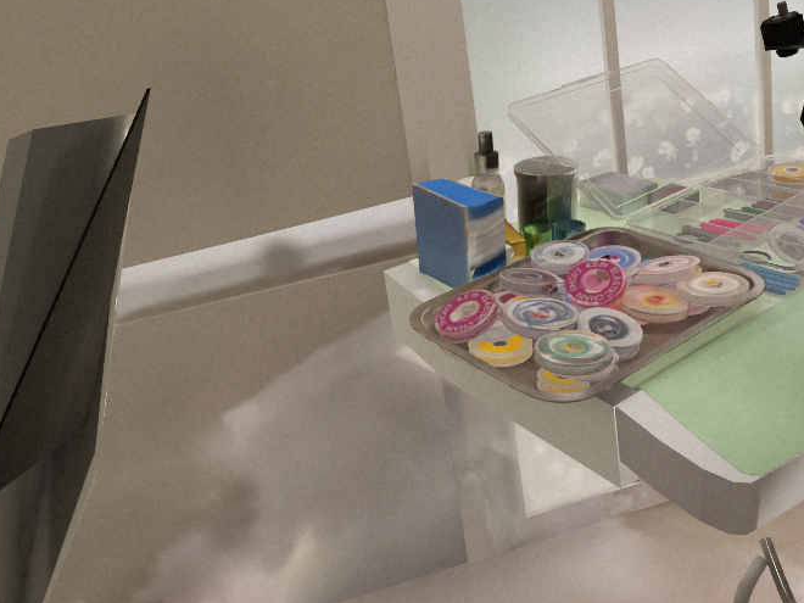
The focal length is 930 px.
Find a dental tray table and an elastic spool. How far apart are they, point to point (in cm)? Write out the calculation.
Dental tray table: at (735, 501), depth ≈ 64.9 cm
Elastic spool: at (552, 310), depth ≈ 75.8 cm
Difference in the image plane ≈ 16.6 cm
Depth difference = 75.8 - 64.9 = 10.9 cm
Total distance = √(difference in the image plane² + depth difference²) = √(16.6² + 10.9²) = 19.9 cm
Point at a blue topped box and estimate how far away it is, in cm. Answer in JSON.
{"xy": [465, 251], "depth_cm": 87.0}
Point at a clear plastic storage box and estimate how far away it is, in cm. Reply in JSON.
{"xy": [623, 116], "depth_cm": 108.2}
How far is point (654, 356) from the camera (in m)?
0.711
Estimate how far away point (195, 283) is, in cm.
108.3
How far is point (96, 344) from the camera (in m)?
0.633
